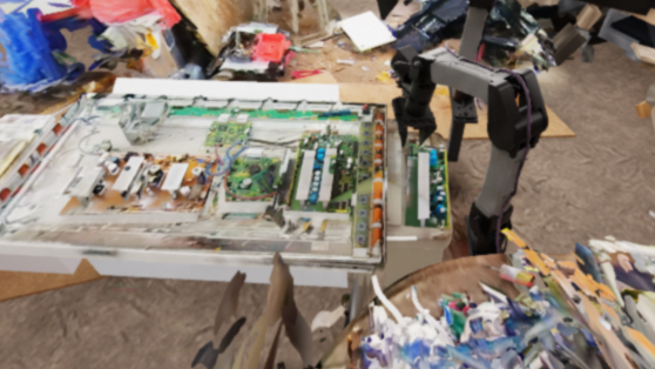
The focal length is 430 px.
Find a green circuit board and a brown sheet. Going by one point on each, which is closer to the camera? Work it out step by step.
Green circuit board: at (430, 212), depth ≈ 113.4 cm
Brown sheet: at (5, 283), depth ≈ 133.3 cm
Comparison: 113.4 < 133.3
Answer: green circuit board
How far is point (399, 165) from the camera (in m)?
1.253
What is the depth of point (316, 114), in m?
1.372
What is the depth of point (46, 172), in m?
1.218
